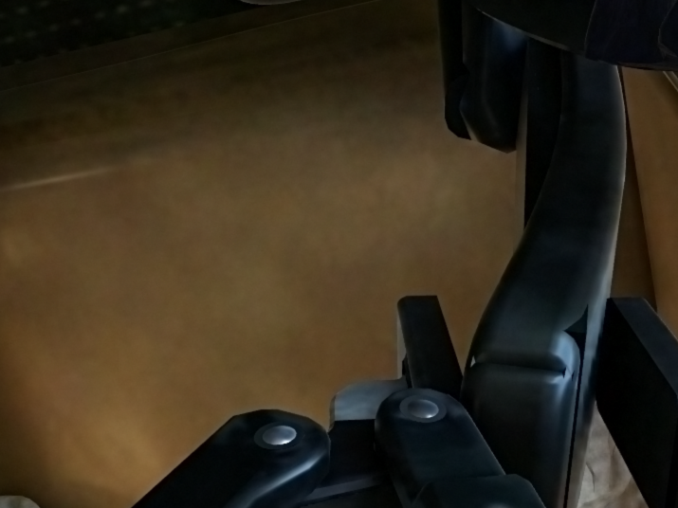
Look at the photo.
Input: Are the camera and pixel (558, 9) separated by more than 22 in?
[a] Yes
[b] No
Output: b
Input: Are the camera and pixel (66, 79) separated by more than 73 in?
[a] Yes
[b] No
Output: b
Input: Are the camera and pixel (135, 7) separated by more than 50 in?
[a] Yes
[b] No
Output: b
